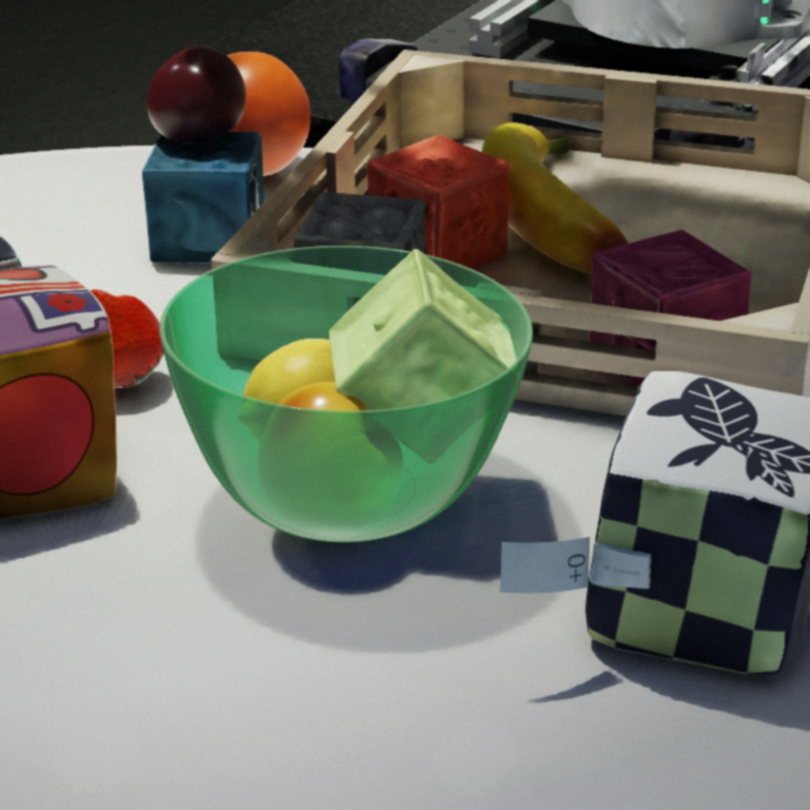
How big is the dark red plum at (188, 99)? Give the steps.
Physical span ~ 5.4 cm
Opposite edges: (150, 119), (240, 73)
Apparent span = sqrt((240 - 150)**2 + (119 - 73)**2) = 101 px
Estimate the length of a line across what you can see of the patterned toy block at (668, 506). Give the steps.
Physical span ~ 10.9 cm
Opposite edges: (640, 653), (695, 374)
Apparent span = sqrt((695 - 640)**2 + (653 - 374)**2) = 284 px
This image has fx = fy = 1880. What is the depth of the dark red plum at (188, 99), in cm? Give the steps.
Distance = focal length * physical span / apparent span = 1880 * 5.4 / 101 = 100.5 cm
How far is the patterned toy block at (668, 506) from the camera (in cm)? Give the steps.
Distance = focal length * physical span / apparent span = 1880 * 10.9 / 284 = 72.2 cm
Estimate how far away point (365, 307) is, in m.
0.79
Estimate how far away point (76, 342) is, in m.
0.77
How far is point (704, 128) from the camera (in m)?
1.09
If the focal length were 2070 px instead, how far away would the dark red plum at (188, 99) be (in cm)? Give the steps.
Distance = focal length * physical span / apparent span = 2070 * 5.4 / 101 = 110.7 cm
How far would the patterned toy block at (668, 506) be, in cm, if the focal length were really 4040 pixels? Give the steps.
Distance = focal length * physical span / apparent span = 4040 * 10.9 / 284 = 155.1 cm
